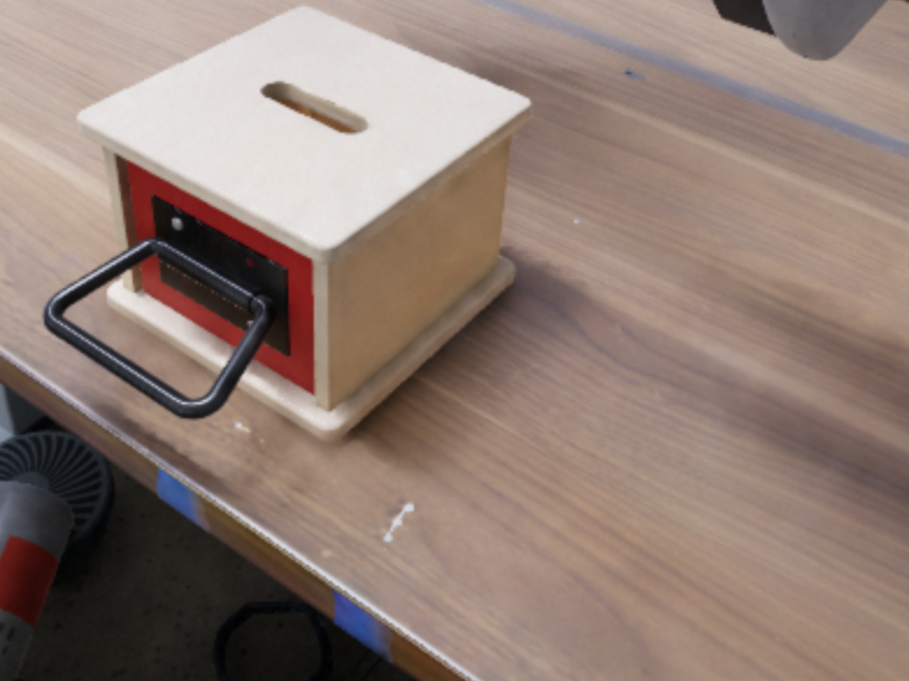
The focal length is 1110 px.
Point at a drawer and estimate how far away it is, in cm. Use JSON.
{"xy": [222, 268], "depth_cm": 49.5}
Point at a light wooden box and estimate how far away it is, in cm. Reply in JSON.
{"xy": [198, 126], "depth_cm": 49.1}
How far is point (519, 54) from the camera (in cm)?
80.2
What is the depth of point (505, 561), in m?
0.453
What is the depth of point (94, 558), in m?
1.424
